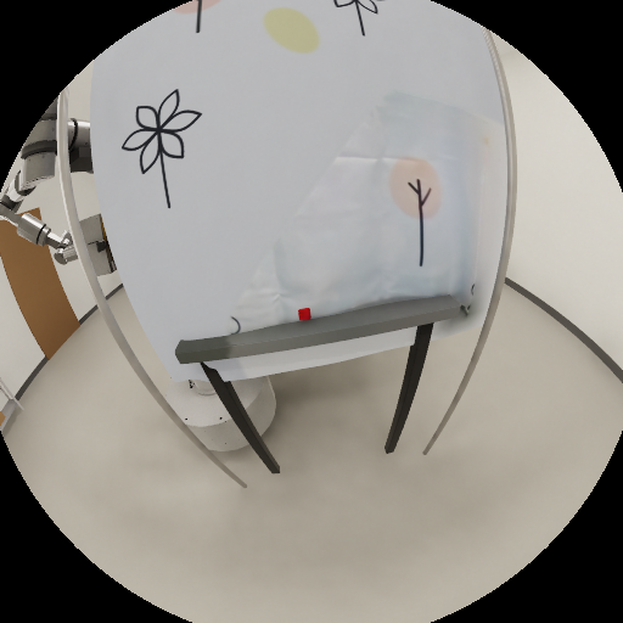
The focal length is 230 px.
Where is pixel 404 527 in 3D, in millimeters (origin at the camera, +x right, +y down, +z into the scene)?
(343, 796, 528)

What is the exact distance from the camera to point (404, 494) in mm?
649

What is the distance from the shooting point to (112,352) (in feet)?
5.52

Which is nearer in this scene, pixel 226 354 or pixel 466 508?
pixel 226 354

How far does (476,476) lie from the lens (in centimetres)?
61.3

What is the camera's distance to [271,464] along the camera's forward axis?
744 mm

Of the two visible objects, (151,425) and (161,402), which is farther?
(151,425)

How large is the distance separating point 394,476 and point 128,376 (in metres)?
1.93

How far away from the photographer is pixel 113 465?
2.403ft

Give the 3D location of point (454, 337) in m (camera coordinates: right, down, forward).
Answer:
(1.010, 0.185, 1.399)

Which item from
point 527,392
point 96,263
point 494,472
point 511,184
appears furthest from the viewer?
point 527,392

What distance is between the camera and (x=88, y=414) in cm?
101.0

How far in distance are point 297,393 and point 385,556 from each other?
3.035 ft

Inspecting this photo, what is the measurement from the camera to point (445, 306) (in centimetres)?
42.1

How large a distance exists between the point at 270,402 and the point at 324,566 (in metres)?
0.76

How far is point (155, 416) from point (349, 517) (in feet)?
3.93

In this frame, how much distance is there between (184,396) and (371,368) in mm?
1017

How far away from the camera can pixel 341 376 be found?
4.170ft

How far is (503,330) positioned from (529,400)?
2.302 ft

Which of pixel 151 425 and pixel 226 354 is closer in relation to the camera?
pixel 226 354

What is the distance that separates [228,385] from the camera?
51.2 cm

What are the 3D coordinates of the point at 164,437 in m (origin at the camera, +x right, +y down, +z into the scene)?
(-0.808, 0.694, 0.951)

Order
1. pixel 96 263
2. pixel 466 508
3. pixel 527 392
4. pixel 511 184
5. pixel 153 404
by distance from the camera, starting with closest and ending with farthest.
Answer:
pixel 511 184
pixel 96 263
pixel 466 508
pixel 527 392
pixel 153 404
